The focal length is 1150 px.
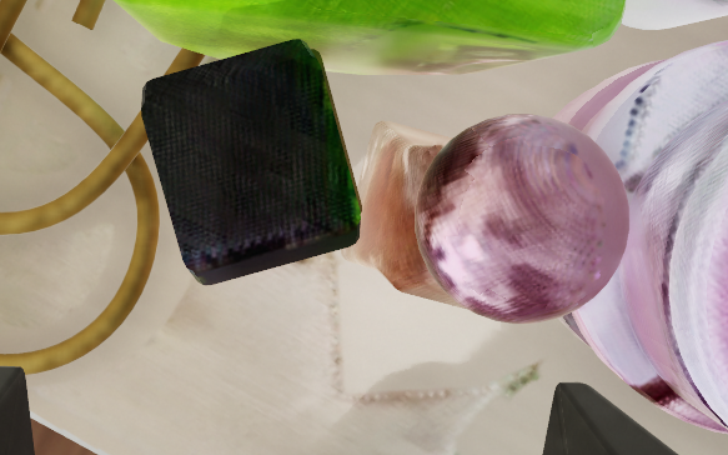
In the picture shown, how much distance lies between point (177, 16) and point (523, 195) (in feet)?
0.231

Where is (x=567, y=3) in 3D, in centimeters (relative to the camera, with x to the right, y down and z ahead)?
(3.3, -3.6, 18.9)

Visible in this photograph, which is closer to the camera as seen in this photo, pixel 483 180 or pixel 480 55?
pixel 483 180

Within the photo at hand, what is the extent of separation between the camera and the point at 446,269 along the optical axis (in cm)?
18.1

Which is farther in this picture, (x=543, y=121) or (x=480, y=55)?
(x=480, y=55)

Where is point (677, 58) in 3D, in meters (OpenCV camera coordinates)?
(0.058, -0.032, 0.219)

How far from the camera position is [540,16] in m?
0.190

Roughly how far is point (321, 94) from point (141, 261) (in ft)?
0.388

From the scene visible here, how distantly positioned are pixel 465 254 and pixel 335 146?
0.090 ft

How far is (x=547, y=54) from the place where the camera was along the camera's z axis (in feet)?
0.665

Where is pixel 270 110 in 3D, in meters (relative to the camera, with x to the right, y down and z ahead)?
(-0.013, -0.017, 0.164)

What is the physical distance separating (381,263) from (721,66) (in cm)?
7.2

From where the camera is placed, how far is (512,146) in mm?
177

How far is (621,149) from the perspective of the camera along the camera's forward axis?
21.3 centimetres

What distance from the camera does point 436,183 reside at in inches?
7.15

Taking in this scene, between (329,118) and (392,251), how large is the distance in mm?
60

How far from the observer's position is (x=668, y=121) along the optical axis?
21.3 centimetres

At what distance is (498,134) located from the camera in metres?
0.179

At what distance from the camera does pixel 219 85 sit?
0.163m

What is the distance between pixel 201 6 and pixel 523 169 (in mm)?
61

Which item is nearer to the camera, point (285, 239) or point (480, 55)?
point (285, 239)
